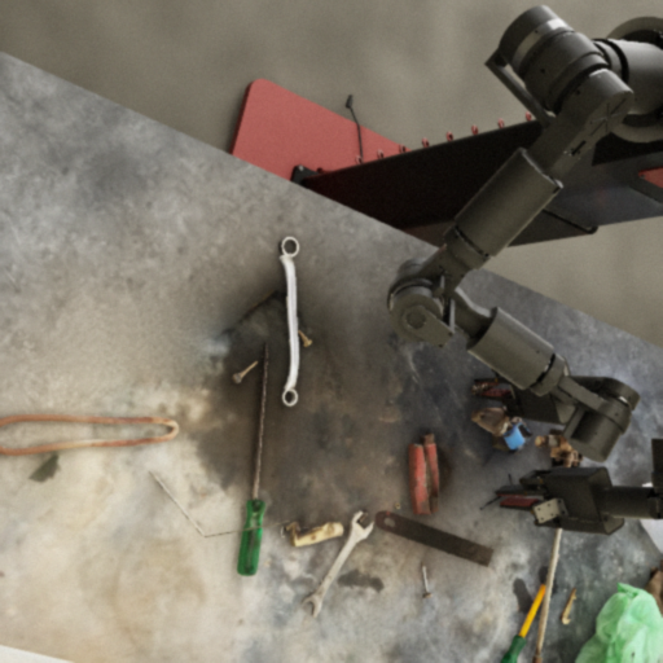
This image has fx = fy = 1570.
Q: Depth reading at the silver open end spanner seen at (321,589)? Answer in centimeters.
A: It's 229 cm away.
Q: If I'm looking through this camera, how far away is the silver ring spanner seen at (294,339)? Answer in centimeters.
A: Looks like 228 cm.
Q: From where this photo was taken, how far away is the long screwdriver seen at (251,547)? Answer in centimeters.
A: The long screwdriver seen at (251,547) sits about 220 cm away.
Q: Along the viewing direction, how far away is the spot at (92,468)? Answer in centimeters.
A: Estimated at 211 cm.
Q: Estimate how far from the lens the spot at (20,149) is. Answer in centimeters.
A: The spot at (20,149) sits about 207 cm away.
Q: Is the flat dark metal strip seen at (470,552) out past 150 cm from the camera? Answer yes or no.
A: Yes.
Q: What's the camera's distance to the spot at (137,286)? Answer in centimeters.
A: Estimated at 216 cm.
Q: Has the spot at (346,280) got more than 500 cm of space between it and the camera? Answer yes or no.
A: No.
